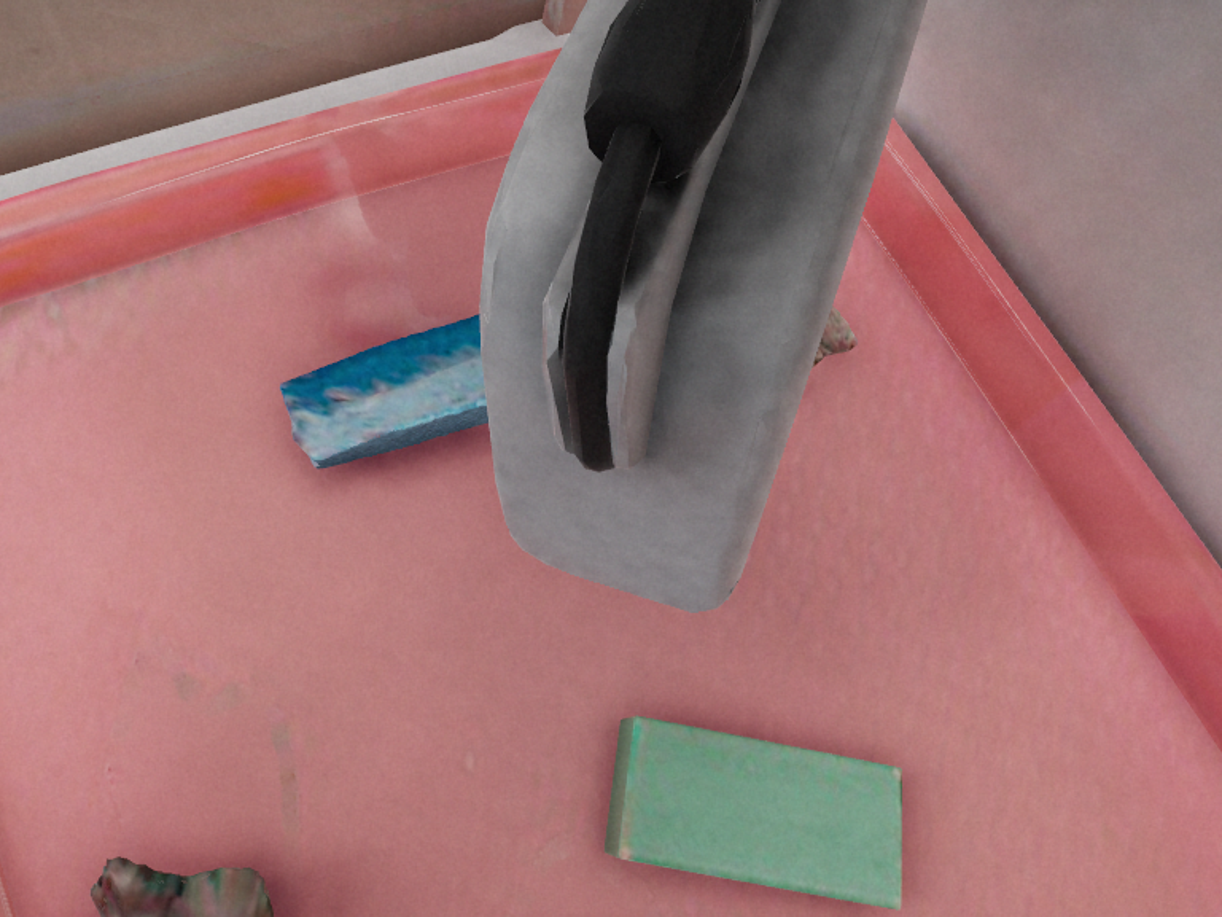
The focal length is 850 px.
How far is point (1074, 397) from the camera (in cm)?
22.8
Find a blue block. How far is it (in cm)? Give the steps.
Position in the image: (441, 365)
Edges: (377, 345), (407, 445)
Size in pixels = sqrt((407 - 377)**2 + (445 - 345)**2) = 104 px
Physical size ~ 2.5 cm
Depth = focal length * physical size / size in pixels = 850 * 2.5 / 104 = 20.4 cm
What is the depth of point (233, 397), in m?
0.210
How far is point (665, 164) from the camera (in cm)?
6.7
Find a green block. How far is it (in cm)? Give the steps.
Position in the image: (661, 792)
Edges: (612, 784), (901, 837)
Size in pixels = sqrt((901 - 612)**2 + (837 - 784)**2) = 294 px
Physical size ~ 6.4 cm
Depth = focal length * physical size / size in pixels = 850 * 6.4 / 294 = 18.5 cm
